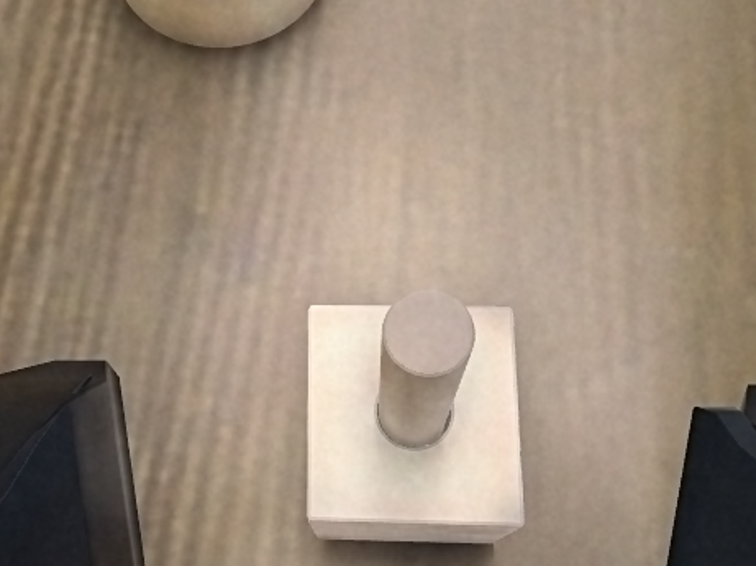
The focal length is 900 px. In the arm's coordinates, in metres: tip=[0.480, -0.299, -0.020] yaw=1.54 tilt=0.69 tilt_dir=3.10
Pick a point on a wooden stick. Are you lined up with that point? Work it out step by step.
Wooden stick: pixel (428, 322)
Going straight down, the gripper lands at: (388, 515)
Gap right in the picture: about 0.004 m
Gap up in the picture: about 0.015 m
Picture right, in the arm's axes = (cos(yaw), sin(yaw)) = (cos(1.54), sin(1.54)) = (0.031, 1.000)
Picture up, in the arm's axes = (-sin(yaw), cos(yaw)) = (-1.000, 0.031)
Move = gap right * picture right + gap up * picture up = 0.004 * (0.031, 1.000) + 0.015 * (-1.000, 0.031) = (-0.015, 0.004) m
Target = tip + move = (0.480, -0.299) + (-0.015, 0.004) = (0.465, -0.295) m
Length of the move = sqrt((-0.015)^2 + 0.004^2) = 0.016 m
Lined up (within 0.02 m)? 0.016 < 0.02, so yes
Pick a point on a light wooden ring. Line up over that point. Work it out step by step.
Light wooden ring: pixel (255, 18)
Going straight down, the gripper lands at: (388, 515)
Gap right in the picture: about -0.023 m
Gap up in the picture: about 0.090 m
Picture right, in the arm's axes = (cos(yaw), sin(yaw)) = (cos(1.54), sin(1.54)) = (0.031, 1.000)
Picture up, in the arm's axes = (-sin(yaw), cos(yaw)) = (-1.000, 0.031)
Move = gap right * picture right + gap up * picture up = -0.023 * (0.031, 1.000) + 0.090 * (-1.000, 0.031) = (-0.091, -0.020) m
Target = tip + move = (0.480, -0.299) + (-0.091, -0.020) = (0.389, -0.319) m
Length of the move = sqrt((-0.091)^2 + (-0.020)^2) = 0.093 m
Lined up already (within 0.02 m)? 0.093 >= 0.02, so no
